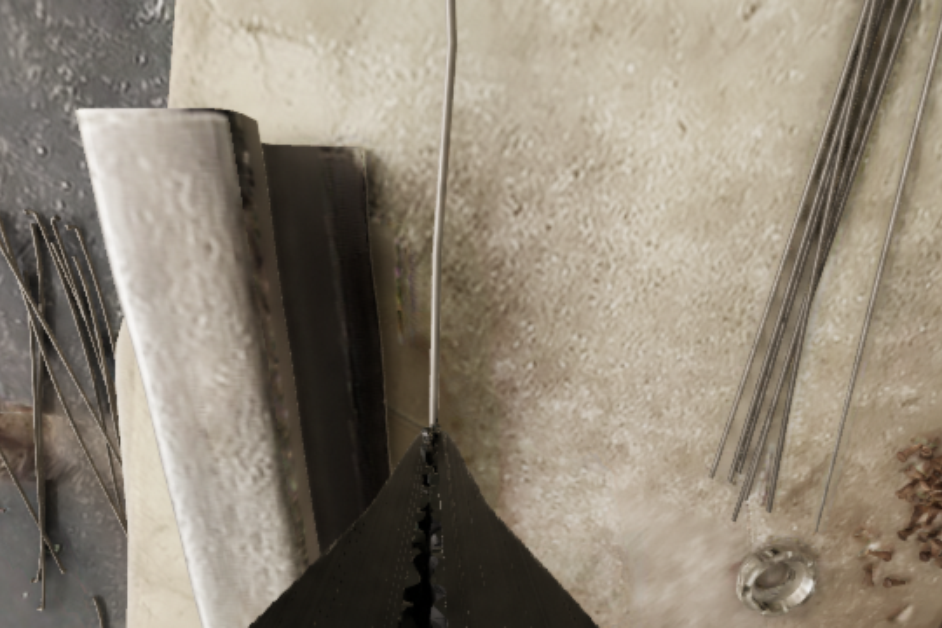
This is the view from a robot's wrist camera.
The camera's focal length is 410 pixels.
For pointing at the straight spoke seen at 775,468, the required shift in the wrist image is down.
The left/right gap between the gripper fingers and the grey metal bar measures 4.3 centimetres to the left.
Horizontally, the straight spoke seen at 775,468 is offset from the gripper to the right.
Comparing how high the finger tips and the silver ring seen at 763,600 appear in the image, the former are higher.
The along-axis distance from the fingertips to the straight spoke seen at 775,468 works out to 5.4 centimetres.
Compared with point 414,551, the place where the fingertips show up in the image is higher.
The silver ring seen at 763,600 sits 21.9 centimetres from the gripper's fingertips.
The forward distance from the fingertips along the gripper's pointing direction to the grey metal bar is 2.1 centimetres.
